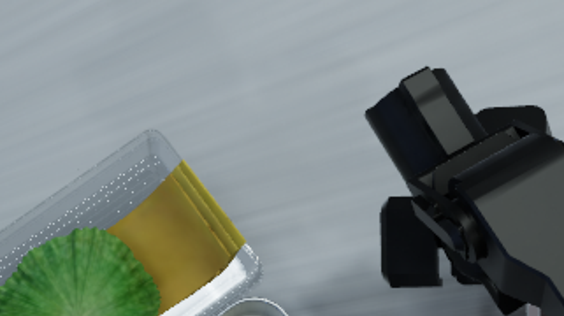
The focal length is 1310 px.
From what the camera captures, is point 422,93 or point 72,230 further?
point 72,230

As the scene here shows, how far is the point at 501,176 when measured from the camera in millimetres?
678

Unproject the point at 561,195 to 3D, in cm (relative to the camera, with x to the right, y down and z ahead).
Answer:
(14.5, 2.0, 67.1)

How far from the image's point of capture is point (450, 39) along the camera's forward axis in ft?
3.500

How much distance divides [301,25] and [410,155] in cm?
32.6

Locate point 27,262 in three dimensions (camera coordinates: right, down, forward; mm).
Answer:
(-183, 75, 956)

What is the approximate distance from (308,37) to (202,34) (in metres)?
0.085

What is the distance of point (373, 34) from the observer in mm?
1064

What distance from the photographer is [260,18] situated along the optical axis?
1063 mm

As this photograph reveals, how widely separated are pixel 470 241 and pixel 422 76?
0.118m

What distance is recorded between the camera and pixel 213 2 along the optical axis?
3.492 ft

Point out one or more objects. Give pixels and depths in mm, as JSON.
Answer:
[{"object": "green lettuce leaf", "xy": [65, 297], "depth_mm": 951}, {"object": "yellow cheese slice", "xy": [171, 253], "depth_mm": 968}]

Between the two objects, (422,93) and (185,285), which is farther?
(185,285)

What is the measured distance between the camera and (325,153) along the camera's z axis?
1.036m

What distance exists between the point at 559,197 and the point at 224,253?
0.329m

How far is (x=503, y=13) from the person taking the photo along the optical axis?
1075 millimetres

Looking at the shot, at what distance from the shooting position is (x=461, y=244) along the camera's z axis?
68.6 centimetres
